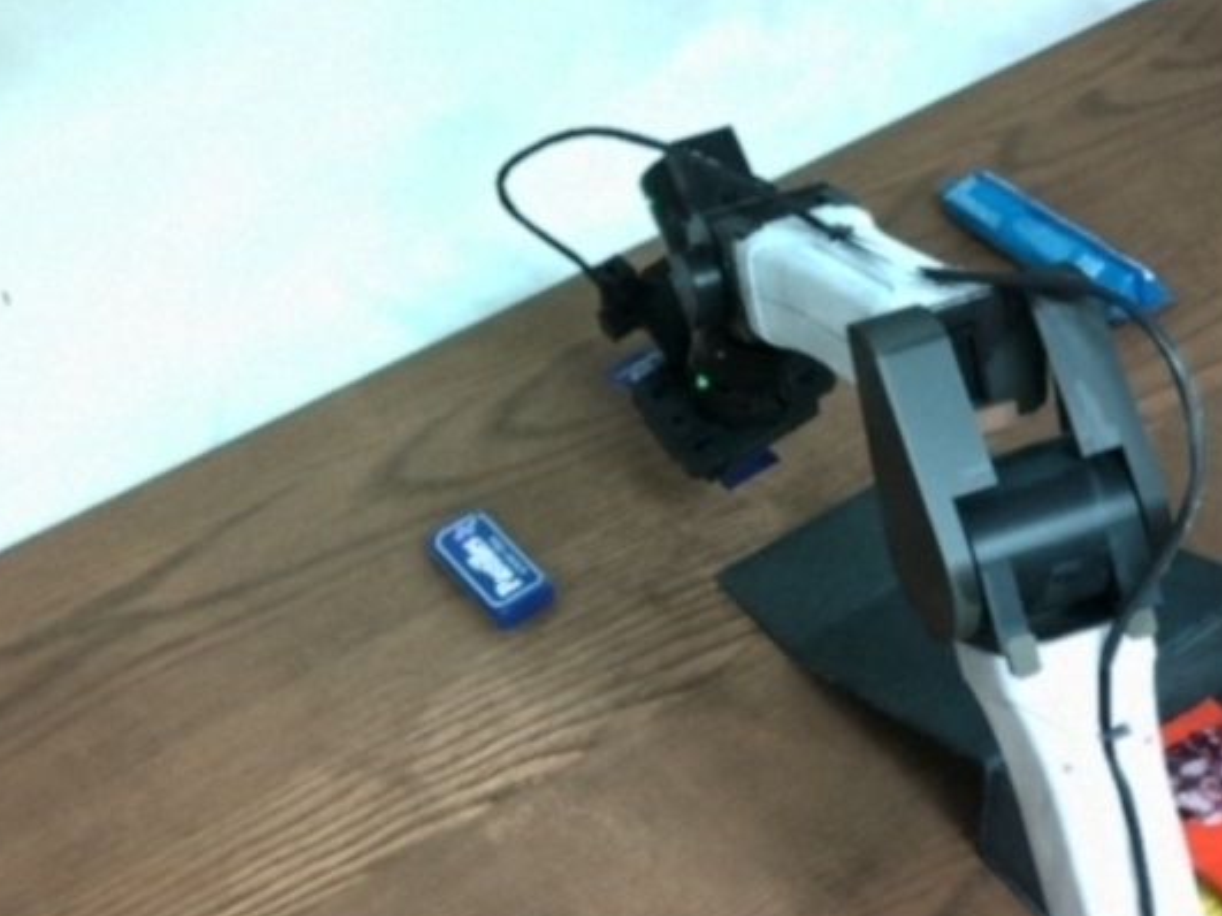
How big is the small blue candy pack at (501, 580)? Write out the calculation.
Real span: about 8.1 cm
Opposite edges: (446, 526), (535, 614)
Span in the image = sqrt((535 - 446)^2 + (614 - 526)^2) = 125 px
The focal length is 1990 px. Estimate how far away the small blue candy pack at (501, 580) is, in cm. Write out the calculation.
Depth = focal length * real span / span in the image = 1990 * 8.1 / 125 = 129.0 cm
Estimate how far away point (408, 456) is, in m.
1.31
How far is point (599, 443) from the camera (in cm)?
130.3
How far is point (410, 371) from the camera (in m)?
1.37
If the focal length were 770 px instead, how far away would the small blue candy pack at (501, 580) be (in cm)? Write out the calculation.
Depth = focal length * real span / span in the image = 770 * 8.1 / 125 = 49.9 cm
